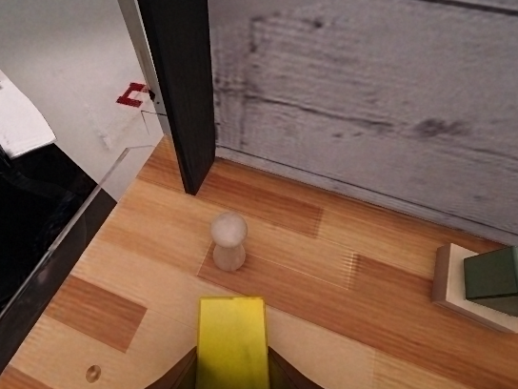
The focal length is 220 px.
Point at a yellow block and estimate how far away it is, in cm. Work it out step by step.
Location: (243, 369)
Edges: (196, 372), (268, 372)
Size in pixels = 268 - 196 = 72 px
Physical size ≈ 2.8 cm
Depth = focal length × physical size / size in pixels = 220 × 2.8 / 72 = 8.6 cm
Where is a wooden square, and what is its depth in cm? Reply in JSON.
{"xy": [452, 287], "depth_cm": 14.3}
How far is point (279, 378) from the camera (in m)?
0.069
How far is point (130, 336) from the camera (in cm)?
14.2
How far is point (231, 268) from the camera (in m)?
0.155
